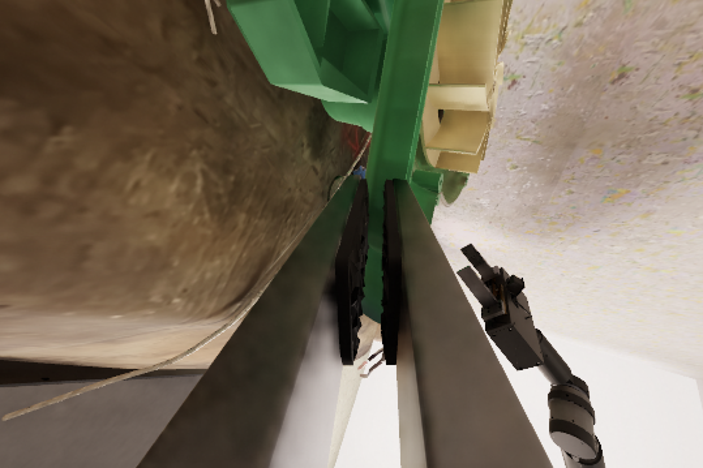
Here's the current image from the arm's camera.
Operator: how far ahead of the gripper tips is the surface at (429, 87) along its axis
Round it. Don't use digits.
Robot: five centimetres
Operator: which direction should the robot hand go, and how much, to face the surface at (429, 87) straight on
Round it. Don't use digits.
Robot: two centimetres to the right, then four centimetres up
